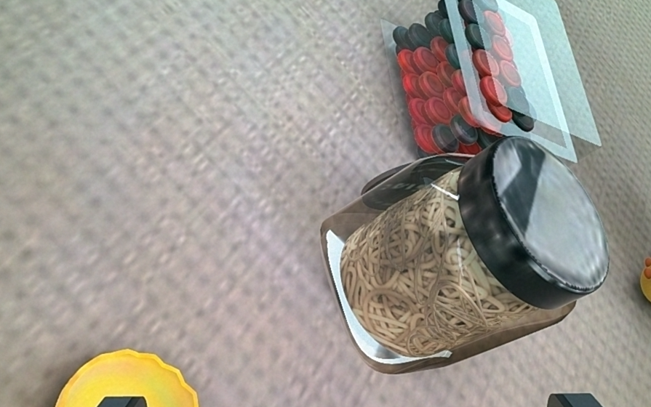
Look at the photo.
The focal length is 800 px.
| camera depth of the glass jar located at [389, 240] | 12.3 in |
| camera depth of the spot at pixel [578, 184] | 12.8 in |
| camera depth of the spot at pixel [509, 257] | 11.1 in |
